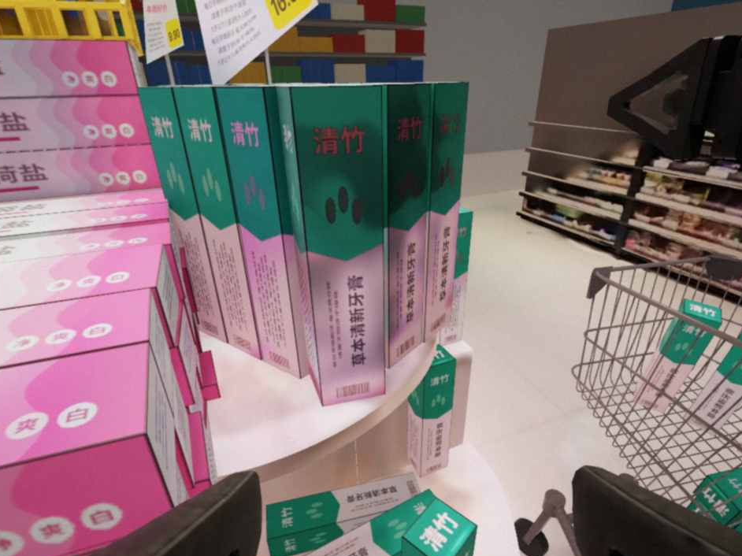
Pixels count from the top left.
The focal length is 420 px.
Homework: in the wrist camera image, how far above or below the gripper axis is the pink carton at x=64, y=62?
A: 156 mm up
B: 156 mm down
A

How far is it from the fingertips to the carton at x=346, y=235?
A: 200 mm
B: 127 mm
C: 313 mm
A

How much does the wrist need to advance for the fingertips to be even with the pink carton at x=64, y=62?
A: 86 mm
B: 162 mm
C: 305 mm
C

